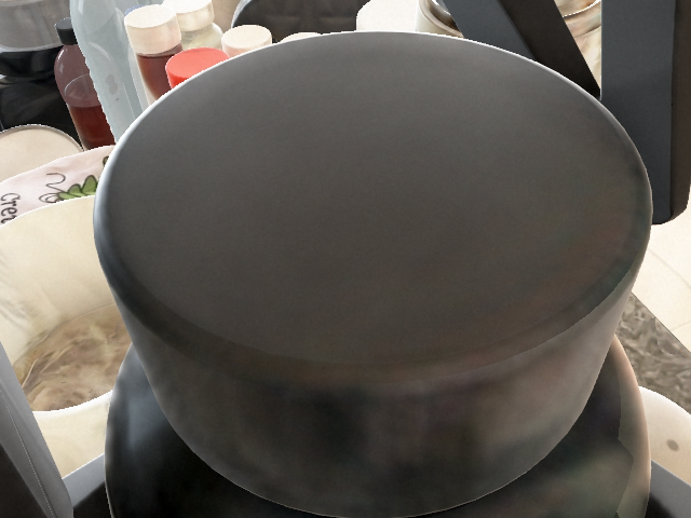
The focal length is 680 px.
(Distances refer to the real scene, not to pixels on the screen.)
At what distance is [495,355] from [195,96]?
3.9 cm

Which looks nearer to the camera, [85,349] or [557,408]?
[557,408]

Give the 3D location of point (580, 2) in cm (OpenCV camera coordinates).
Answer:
(7.8, -8.6, 22.6)

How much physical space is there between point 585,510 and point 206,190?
0.05m

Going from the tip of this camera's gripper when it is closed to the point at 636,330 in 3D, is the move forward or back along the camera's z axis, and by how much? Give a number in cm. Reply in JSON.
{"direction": "forward", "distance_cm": 32.8}

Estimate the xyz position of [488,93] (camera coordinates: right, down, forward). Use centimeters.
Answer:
(1.3, -1.5, 6.3)

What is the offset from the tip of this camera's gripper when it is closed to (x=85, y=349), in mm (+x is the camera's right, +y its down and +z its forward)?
(-194, 34, 382)

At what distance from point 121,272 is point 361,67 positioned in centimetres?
3.2

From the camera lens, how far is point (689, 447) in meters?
0.27

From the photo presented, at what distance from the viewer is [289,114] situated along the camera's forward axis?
6.2 cm

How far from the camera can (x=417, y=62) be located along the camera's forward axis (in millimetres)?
68

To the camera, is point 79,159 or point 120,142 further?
point 79,159

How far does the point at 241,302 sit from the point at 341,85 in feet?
0.09

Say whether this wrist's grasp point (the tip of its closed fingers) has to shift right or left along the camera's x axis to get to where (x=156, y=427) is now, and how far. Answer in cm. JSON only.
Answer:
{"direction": "left", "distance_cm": 2.5}

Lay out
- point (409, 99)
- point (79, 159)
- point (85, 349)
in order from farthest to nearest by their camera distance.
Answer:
point (79, 159) > point (85, 349) > point (409, 99)

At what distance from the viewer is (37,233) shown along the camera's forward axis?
484 millimetres

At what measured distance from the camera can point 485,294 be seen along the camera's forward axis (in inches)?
1.81

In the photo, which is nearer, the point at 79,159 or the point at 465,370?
the point at 465,370

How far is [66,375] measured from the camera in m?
0.47

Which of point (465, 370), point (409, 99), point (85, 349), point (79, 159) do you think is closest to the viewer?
point (465, 370)

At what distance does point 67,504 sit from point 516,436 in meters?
0.04

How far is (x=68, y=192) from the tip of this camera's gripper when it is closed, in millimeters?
558

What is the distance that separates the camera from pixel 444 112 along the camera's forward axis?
0.06 meters

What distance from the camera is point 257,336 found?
0.04 metres

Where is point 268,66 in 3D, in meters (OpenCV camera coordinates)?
(-0.008, -0.020, 0.069)

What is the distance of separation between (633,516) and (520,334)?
3.7cm

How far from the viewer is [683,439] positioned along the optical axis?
0.27 m
